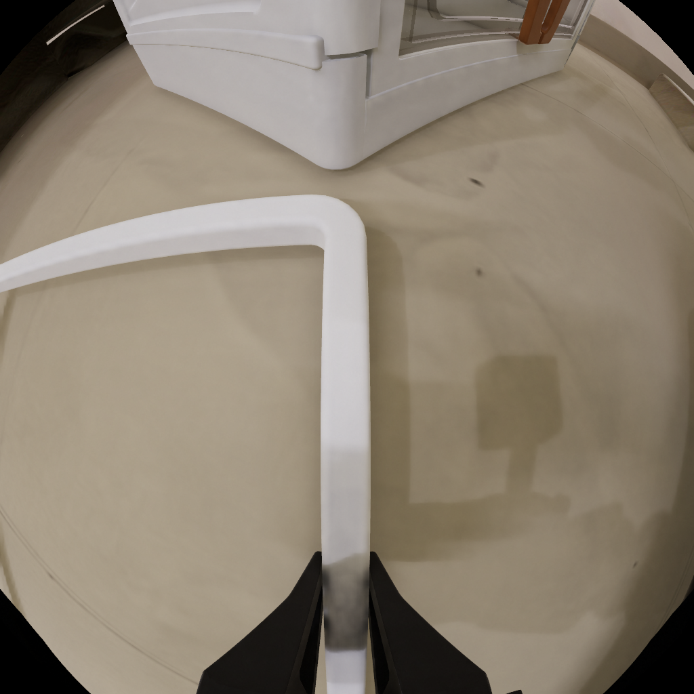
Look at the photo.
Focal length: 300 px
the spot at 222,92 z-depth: 16 cm
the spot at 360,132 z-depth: 15 cm
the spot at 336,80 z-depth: 10 cm
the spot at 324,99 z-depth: 12 cm
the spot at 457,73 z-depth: 15 cm
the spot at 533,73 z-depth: 21 cm
